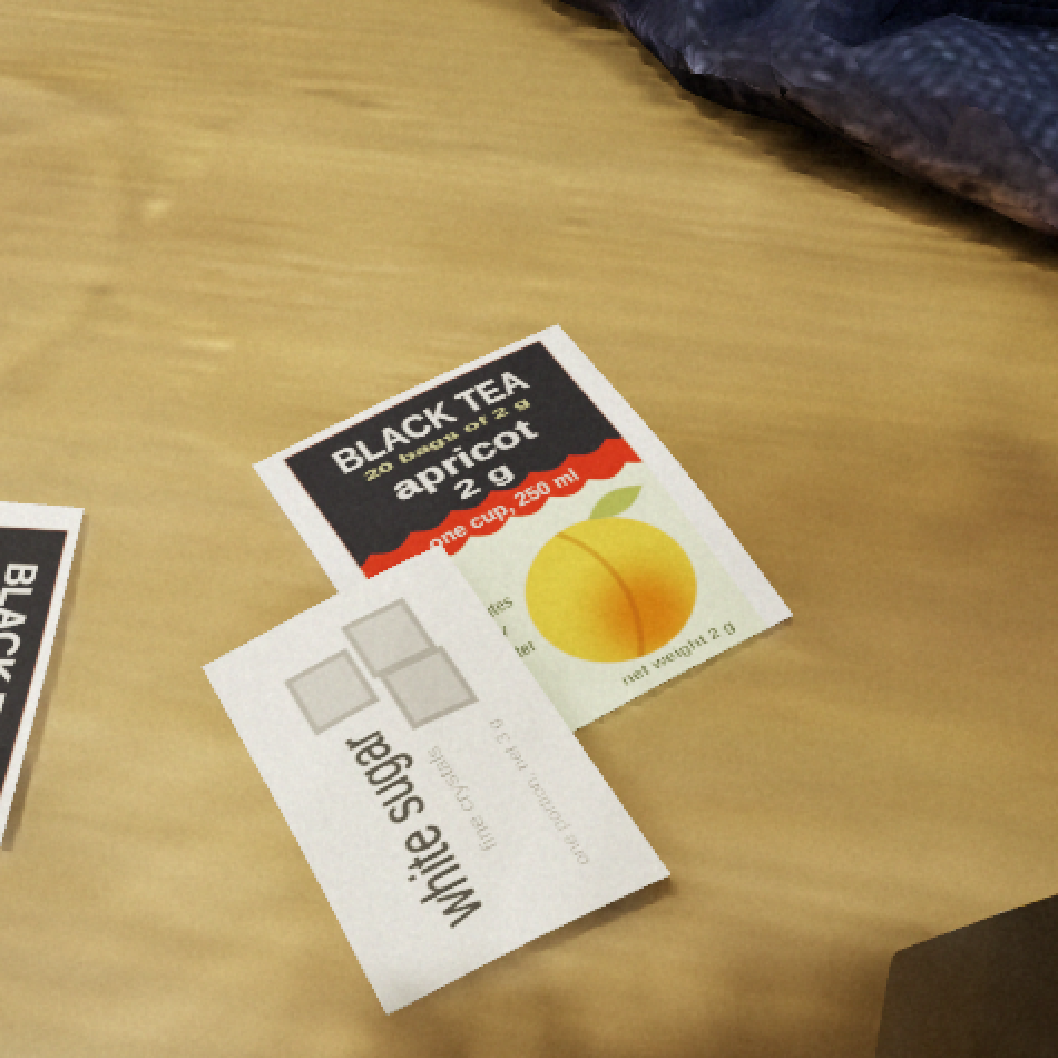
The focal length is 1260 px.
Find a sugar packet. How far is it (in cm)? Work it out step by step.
Pixel: (468, 845)
Edge pixels: (298, 843), (554, 707)
Size in pixels = √((554 − 298)² + (843 − 707)²) = 290 px
Physical size ≈ 3.8 cm
Distance from the camera = focal length × physical size / size in pixels = 1260 × 3.8 / 290 = 16.5 cm
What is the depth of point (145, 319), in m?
0.218
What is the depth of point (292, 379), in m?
0.210
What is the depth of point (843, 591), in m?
0.186
